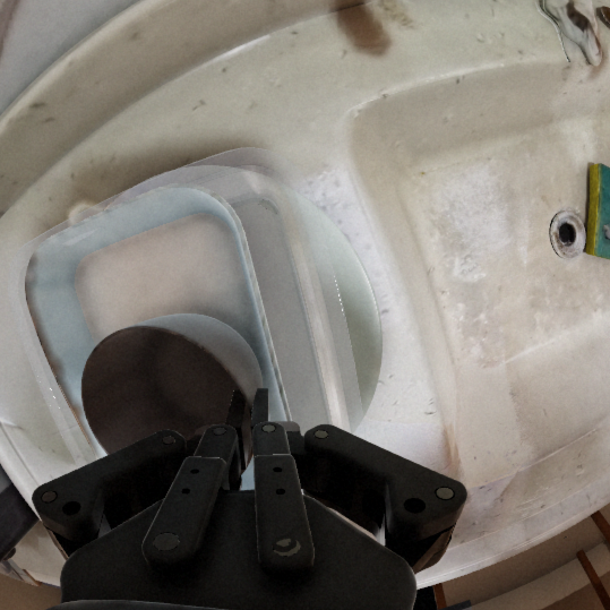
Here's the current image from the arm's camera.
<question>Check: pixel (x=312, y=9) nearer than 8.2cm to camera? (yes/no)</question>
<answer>No.</answer>
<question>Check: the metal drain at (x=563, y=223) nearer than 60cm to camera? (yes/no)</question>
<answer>Yes.</answer>
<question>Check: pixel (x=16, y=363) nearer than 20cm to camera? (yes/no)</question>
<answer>No.</answer>
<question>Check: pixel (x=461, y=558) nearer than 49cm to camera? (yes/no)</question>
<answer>Yes.</answer>
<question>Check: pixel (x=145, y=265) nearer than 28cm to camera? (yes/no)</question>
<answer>Yes.</answer>
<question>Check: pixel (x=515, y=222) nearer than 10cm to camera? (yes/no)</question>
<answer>No.</answer>
